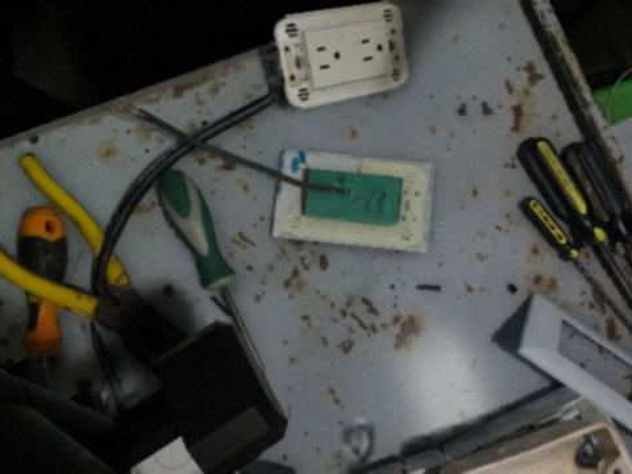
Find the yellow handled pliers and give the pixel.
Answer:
(149, 319)

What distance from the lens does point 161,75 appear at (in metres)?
0.72

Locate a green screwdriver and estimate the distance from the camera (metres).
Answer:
(194, 231), 0.416 metres

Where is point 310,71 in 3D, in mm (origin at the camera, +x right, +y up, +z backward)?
(-4, 119, -406)

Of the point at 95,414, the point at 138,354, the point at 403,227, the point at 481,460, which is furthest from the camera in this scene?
the point at 403,227

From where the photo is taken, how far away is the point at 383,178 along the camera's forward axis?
0.42m

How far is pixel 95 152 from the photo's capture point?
457mm

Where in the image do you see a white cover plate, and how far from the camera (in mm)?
(535, 345), 376 mm

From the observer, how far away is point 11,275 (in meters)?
0.40

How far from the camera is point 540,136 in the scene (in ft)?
1.47

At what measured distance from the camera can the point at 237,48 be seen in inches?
28.59

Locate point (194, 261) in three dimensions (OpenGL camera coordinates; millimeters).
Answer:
(-96, -19, -444)

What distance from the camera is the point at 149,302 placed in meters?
0.44

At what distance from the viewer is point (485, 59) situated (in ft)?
1.50

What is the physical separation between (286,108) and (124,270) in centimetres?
18.0

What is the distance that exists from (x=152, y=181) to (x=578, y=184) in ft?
1.09

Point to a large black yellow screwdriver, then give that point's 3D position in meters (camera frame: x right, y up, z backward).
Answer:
(577, 212), at (0.195, 0.018, -0.418)

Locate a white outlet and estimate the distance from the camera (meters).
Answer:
(325, 55), 0.409 meters

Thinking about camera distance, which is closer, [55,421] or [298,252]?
[55,421]

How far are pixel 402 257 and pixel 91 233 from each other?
9.43 inches

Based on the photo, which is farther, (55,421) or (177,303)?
(177,303)

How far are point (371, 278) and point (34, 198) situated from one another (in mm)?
277
